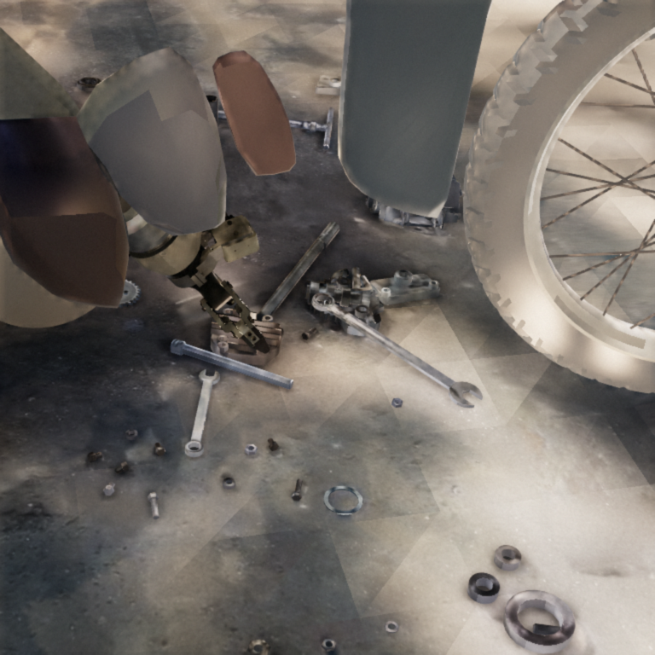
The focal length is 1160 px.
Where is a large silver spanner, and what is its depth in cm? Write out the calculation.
Position in the image: (345, 316)
Opposite edges: (312, 299), (464, 393)
Span in pixels = √((464 − 312)² + (393 − 299)²) = 179 px
True span ≈ 22.2 cm
Distance = focal length × true span / span in pixels = 1160 × 22.2 / 179 = 143.9 cm
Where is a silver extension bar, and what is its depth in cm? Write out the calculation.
Position in the image: (252, 372)
Opposite edges: (170, 344), (293, 383)
Span in pixels = √((293 − 170)² + (383 − 344)²) = 129 px
True span ≈ 15.4 cm
Distance = focal length × true span / span in pixels = 1160 × 15.4 / 129 = 138.5 cm
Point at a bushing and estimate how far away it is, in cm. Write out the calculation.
Position in the image: (481, 598)
Opposite edges: (467, 588), (499, 588)
Span in pixels = 499 − 467 = 32 px
True span ≈ 3.0 cm
Distance = focal length × true span / span in pixels = 1160 × 3.0 / 32 = 108.8 cm
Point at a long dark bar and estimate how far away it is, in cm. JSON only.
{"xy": [287, 287], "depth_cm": 147.7}
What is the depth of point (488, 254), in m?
1.120
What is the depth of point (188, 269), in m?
1.267
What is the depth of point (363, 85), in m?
1.065
